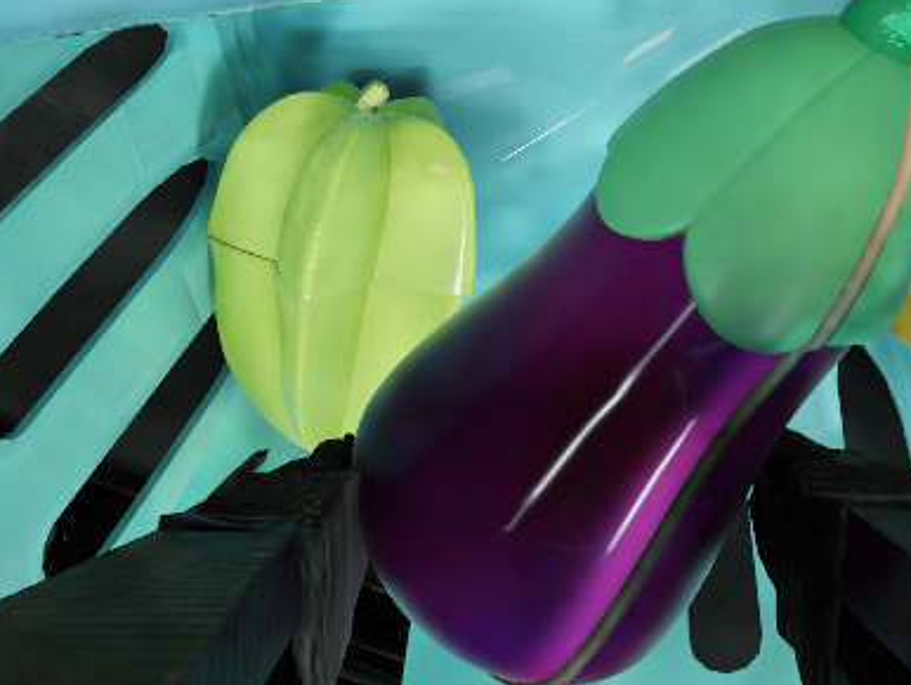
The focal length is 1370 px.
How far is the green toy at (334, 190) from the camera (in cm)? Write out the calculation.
Real size ≈ 4.7 cm
Endpoints: (214, 194), (474, 186)
Size in pixels = √((474 − 214)² + (194 − 186)²) = 260 px
Distance = focal length × real size / size in pixels = 1370 × 4.7 / 260 = 24.8 cm
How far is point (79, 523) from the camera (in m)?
0.311
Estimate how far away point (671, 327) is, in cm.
11.9
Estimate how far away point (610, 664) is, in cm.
13.3
